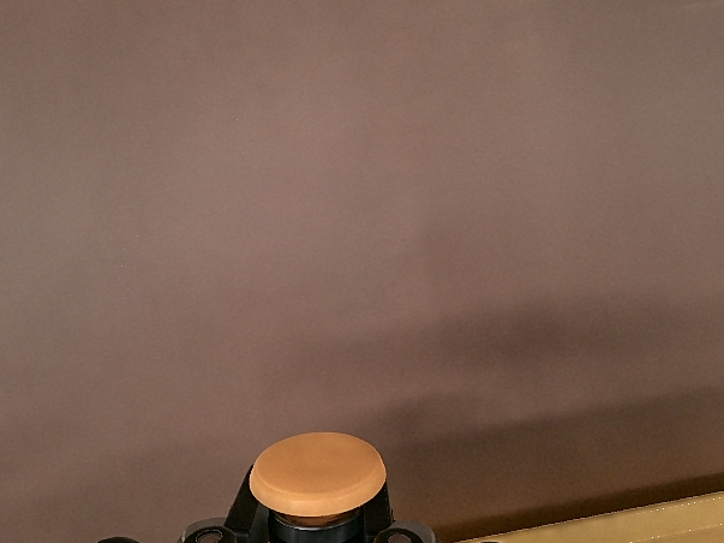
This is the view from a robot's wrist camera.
What depth does the camera see the spot at <461, 177> at?
A: 19.6 inches
B: 39.7 inches
C: 80.5 inches
D: 9.6 inches
D: 9.6 inches

What's the depth of the spot at <150, 248> in this frame?
A: 38.5 inches
B: 9.4 inches
C: 19.0 inches
B: 9.4 inches

Find the distance between the spot at <232, 29> and the camera.
A: 16.7 inches
B: 9.4 inches
B: 9.4 inches

The spot at <473, 166> is how far from the spot at <150, 248>?
A: 4.7 inches
B: 6.8 inches
B: 6.8 inches

